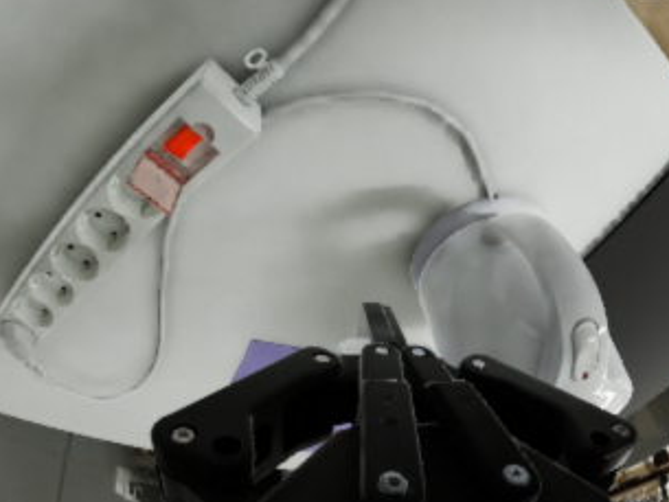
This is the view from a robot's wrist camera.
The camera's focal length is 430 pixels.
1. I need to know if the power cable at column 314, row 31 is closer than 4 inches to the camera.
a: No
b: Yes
a
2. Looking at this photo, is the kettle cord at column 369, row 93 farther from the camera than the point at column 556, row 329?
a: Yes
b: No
a
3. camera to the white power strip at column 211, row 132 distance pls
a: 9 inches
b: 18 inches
a
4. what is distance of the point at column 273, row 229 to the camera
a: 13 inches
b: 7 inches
a
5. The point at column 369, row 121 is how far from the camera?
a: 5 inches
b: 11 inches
b
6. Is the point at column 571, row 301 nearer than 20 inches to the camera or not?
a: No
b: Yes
b
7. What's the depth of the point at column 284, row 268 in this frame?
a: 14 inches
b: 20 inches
a
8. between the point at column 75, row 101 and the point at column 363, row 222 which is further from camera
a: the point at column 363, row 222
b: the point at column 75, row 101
a
